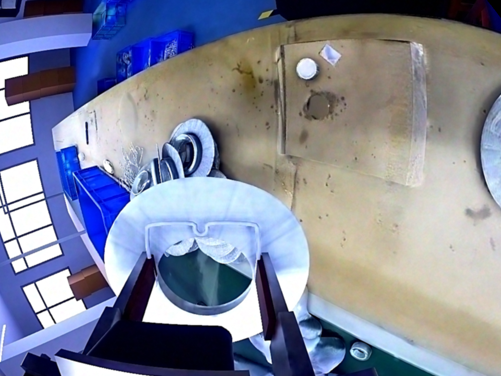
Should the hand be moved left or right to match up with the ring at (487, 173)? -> From what I can see, right.
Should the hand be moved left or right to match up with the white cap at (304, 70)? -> From what I can see, right.
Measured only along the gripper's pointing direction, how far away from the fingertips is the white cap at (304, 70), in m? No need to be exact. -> The white cap at (304, 70) is 0.17 m ahead.
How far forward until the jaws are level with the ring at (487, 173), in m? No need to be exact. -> Around 0.02 m to go.
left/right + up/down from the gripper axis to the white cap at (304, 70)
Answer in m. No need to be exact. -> Move 0.10 m to the right and 0.13 m up.
